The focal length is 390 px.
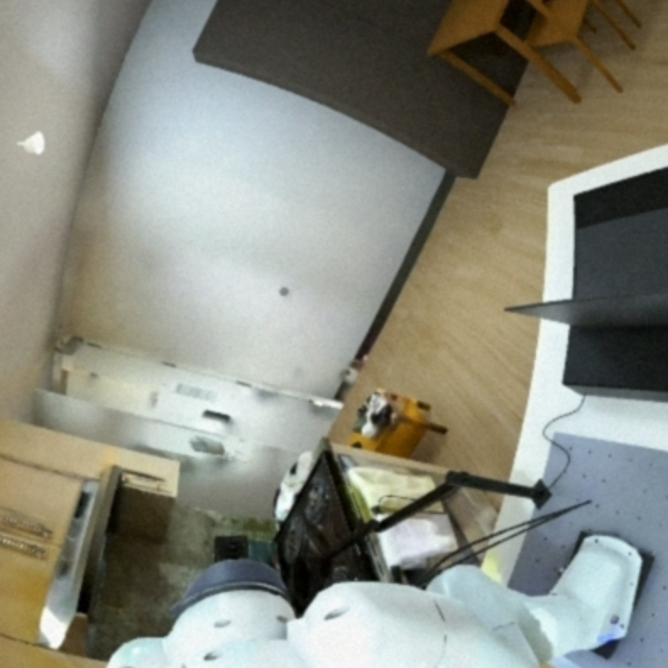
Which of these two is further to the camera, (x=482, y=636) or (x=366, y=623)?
(x=482, y=636)

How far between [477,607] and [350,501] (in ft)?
3.027

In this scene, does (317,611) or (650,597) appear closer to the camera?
(317,611)

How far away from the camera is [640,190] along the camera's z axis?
64.9 centimetres

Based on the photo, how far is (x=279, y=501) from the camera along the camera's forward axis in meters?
1.647

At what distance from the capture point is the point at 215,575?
11.47 inches

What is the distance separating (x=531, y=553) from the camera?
0.700 meters

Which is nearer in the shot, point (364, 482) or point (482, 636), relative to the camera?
point (482, 636)

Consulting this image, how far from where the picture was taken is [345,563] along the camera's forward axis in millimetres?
1080

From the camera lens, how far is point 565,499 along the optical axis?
689mm

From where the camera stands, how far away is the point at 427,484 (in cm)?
136.7

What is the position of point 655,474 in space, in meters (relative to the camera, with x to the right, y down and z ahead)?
(0.608, 0.216, 0.531)

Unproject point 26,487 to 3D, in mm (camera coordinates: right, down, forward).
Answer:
(-1096, 503, 1016)

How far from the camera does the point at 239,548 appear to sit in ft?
4.878

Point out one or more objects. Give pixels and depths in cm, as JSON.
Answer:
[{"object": "laptop", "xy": [655, 273], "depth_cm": 57.5}]

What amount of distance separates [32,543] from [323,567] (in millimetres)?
1003

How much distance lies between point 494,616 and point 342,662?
10.51 inches

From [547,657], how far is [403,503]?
2.852 feet
